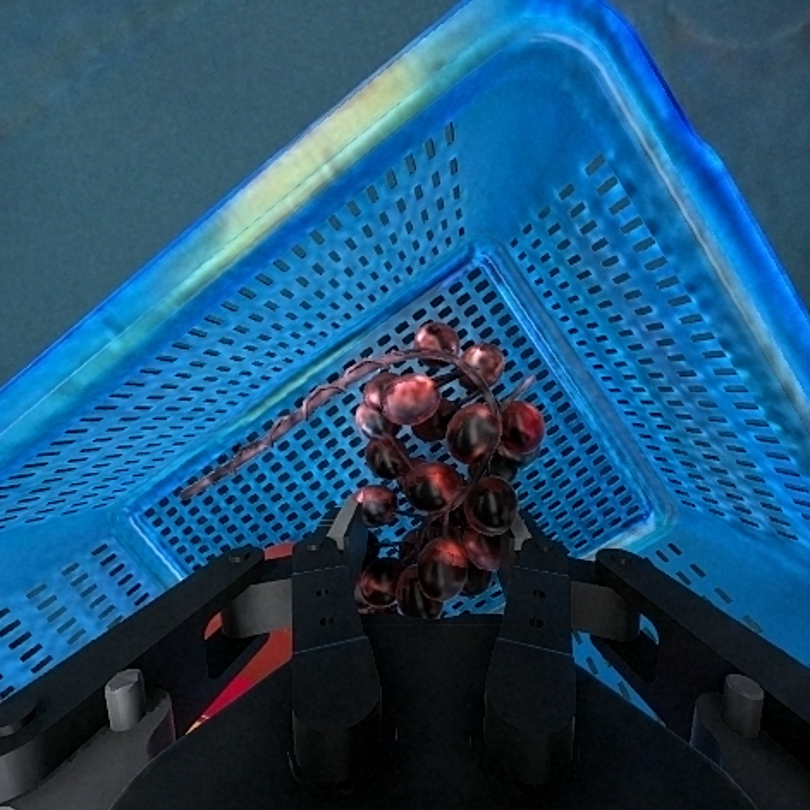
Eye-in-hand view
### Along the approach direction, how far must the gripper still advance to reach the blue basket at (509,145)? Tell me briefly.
1.5 centimetres in the pointing direction.

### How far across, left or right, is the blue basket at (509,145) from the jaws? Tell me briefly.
Roughly 2.9 centimetres to the right.

